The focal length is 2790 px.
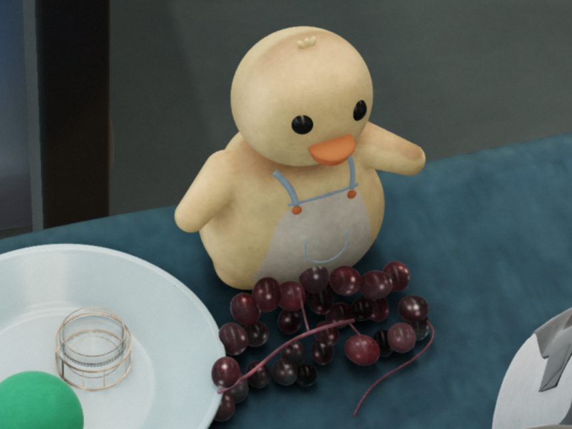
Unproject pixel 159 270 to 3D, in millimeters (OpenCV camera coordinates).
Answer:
(-79, 35, 1759)

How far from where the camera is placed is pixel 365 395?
172.1 centimetres

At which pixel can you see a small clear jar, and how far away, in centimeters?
(96,380), 170.7 centimeters

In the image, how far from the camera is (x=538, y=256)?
180.7 cm

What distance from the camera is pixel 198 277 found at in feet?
5.851

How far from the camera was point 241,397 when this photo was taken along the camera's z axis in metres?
1.707

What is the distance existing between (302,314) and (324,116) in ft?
0.573

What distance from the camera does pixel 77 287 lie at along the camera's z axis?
1.760 meters

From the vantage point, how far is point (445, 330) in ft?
5.781

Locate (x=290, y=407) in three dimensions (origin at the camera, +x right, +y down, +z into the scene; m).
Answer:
(0.002, 0.118, 1.716)

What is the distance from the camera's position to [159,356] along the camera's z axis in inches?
68.15

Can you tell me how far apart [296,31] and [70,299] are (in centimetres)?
23.8

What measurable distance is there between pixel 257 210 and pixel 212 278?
0.296ft

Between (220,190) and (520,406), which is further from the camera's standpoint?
(220,190)

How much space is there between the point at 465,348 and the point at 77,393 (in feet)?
0.804

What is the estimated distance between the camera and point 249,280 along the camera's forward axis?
1749 millimetres

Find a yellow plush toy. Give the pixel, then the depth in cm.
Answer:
(301,204), 170.6 cm

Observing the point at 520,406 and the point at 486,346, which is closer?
the point at 520,406
